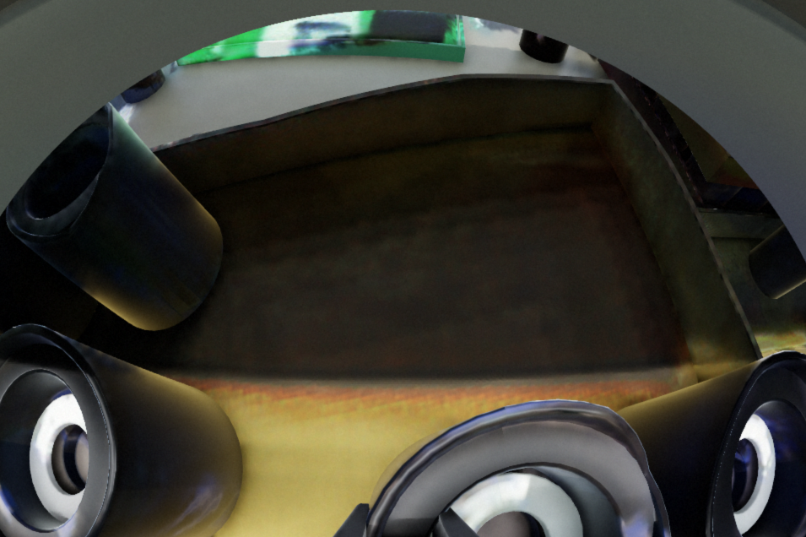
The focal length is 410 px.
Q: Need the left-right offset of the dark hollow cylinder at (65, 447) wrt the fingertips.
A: Looks like 14.9 cm left.
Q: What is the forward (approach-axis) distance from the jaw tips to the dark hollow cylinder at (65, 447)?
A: Around 2.7 cm to go.
